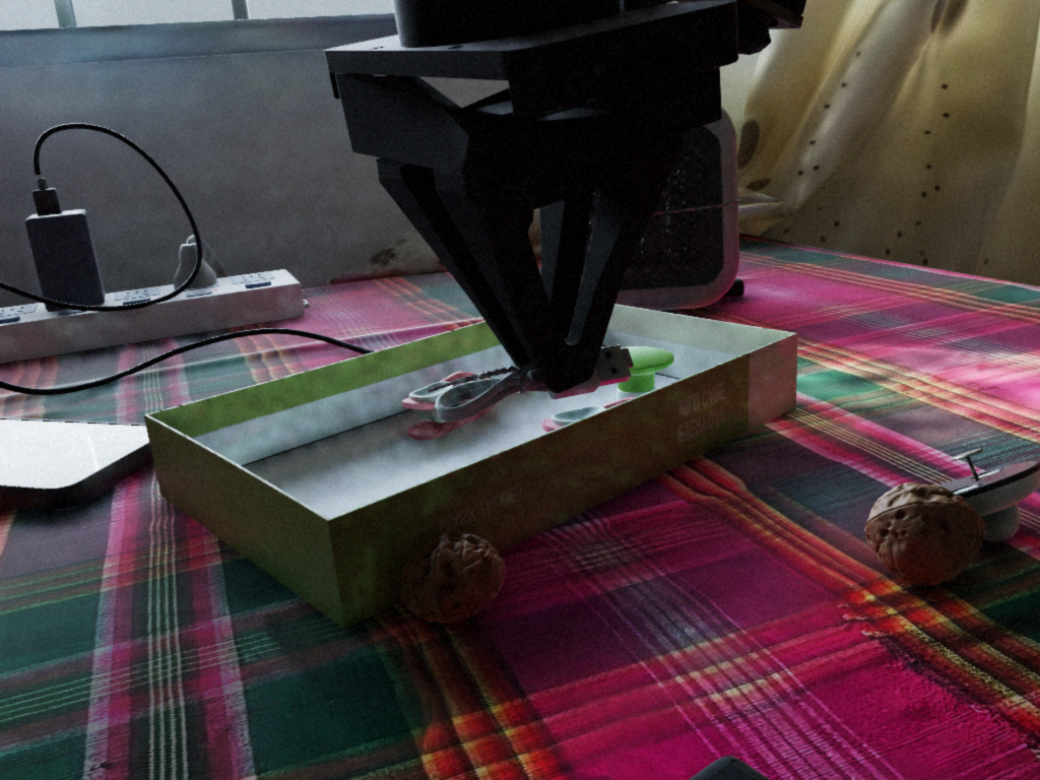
### Can I get the width of the brown walnut at (451, 586)?
31 millimeters.

### Tell me the distance from the camera to the white power strip at (202, 313).
666 millimeters.

### What's the depth to the charger at (52, 247)?
635 millimeters.

